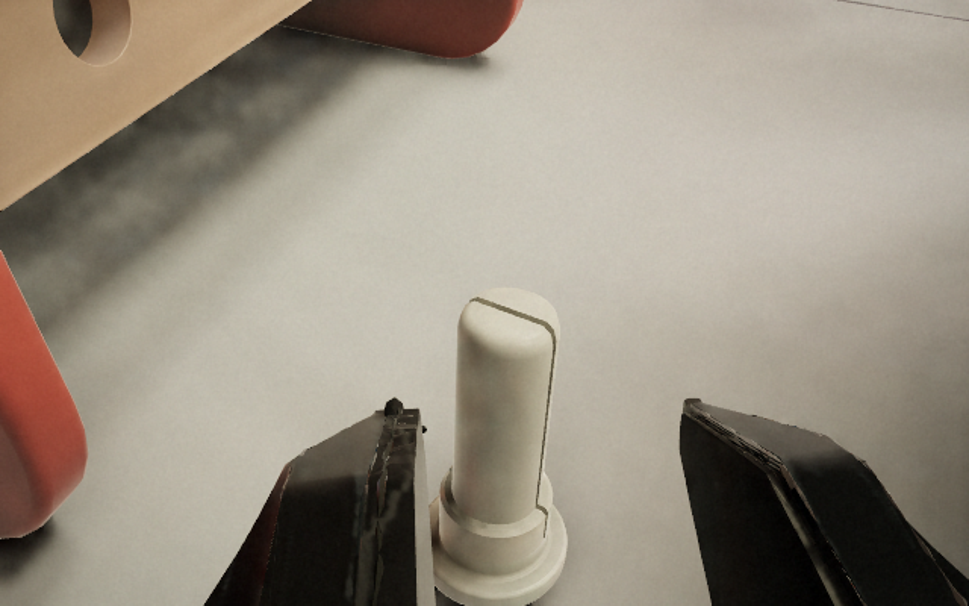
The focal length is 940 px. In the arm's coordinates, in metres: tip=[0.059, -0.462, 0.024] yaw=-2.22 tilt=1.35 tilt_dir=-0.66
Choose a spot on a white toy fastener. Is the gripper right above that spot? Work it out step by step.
White toy fastener: at (523, 544)
Going straight down, the gripper lands: below the image
Gap right in the image ≈ 0.004 m
Gap up in the image ≈ 0.028 m
Image right, in the arm's axes = (cos(yaw), sin(yaw)) = (cos(-2.22), sin(-2.22)) = (-0.605, -0.797)
Image up, in the arm's axes = (-sin(yaw), cos(yaw)) = (0.797, -0.605)
Move = gap right × image right + gap up × image up = 0.004 × (-0.605, -0.797) + 0.028 × (0.797, -0.605) = (0.020, -0.020) m
Goal = tip + move = (0.059, -0.462) + (0.020, -0.020) = (0.079, -0.482) m
Distance to move = √(0.020² + (-0.020)²) = 0.028 m
Lined up (within 0.02 m)? 0.028 ≥ 0.02, so no
